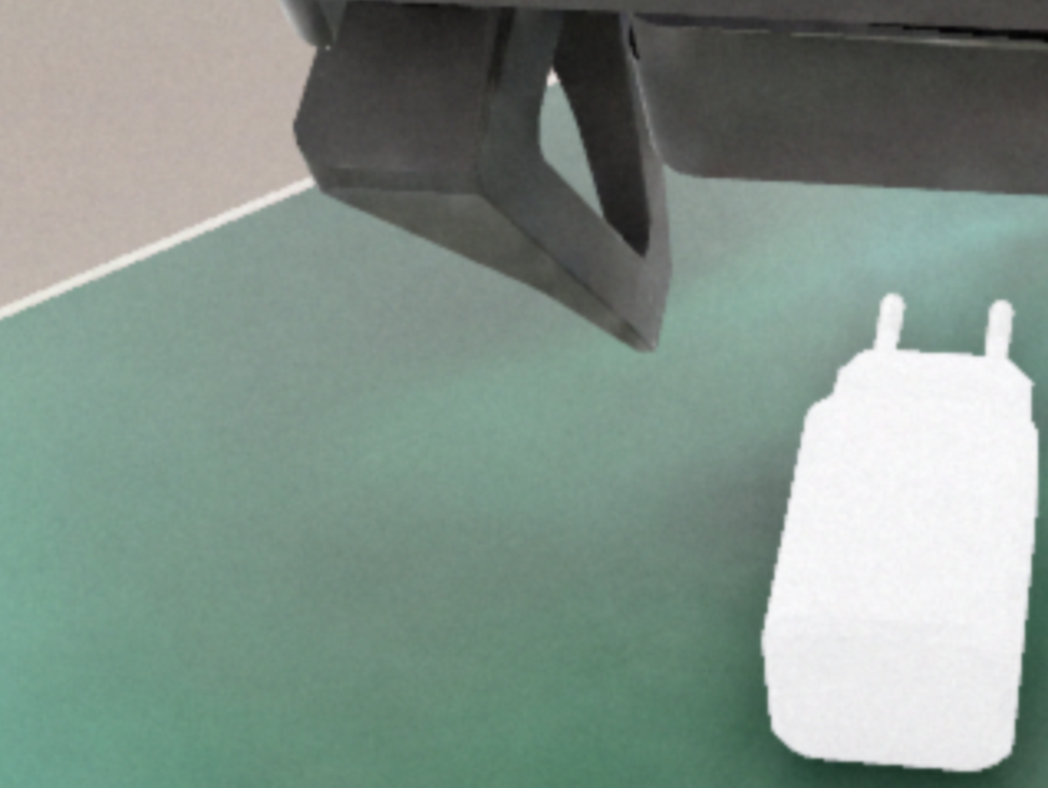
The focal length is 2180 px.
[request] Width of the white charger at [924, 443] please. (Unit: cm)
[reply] 3.8 cm
